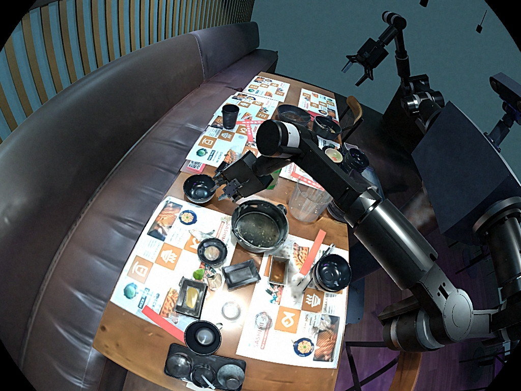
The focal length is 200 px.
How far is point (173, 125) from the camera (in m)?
1.38
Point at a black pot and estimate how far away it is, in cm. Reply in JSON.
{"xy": [260, 233], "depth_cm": 65.2}
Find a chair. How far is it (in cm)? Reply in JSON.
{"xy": [357, 107], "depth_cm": 133.0}
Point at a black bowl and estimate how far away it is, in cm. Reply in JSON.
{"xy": [335, 271], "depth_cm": 57.9}
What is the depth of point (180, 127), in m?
1.37
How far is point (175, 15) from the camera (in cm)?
119.7
